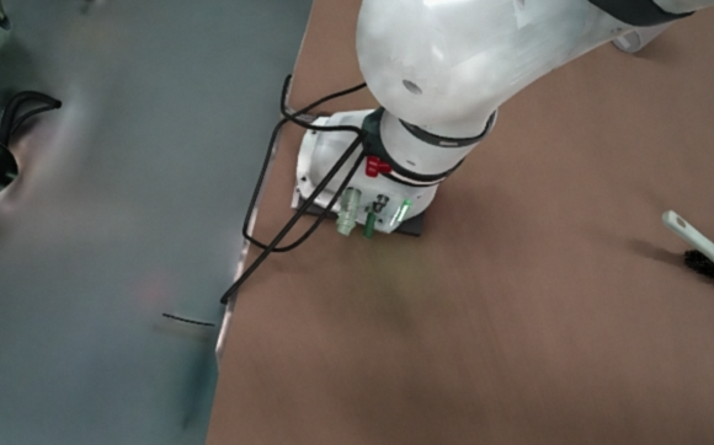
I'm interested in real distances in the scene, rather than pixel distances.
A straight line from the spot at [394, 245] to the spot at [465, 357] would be 197 mm long.
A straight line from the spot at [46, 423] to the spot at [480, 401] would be 1196 mm long.
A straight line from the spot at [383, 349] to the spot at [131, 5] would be 1620 mm long.
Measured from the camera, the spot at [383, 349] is 544 mm away.
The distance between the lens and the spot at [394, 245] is 589 mm.
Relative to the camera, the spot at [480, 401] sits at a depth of 550 mm.
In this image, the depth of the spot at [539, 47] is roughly 230 mm.
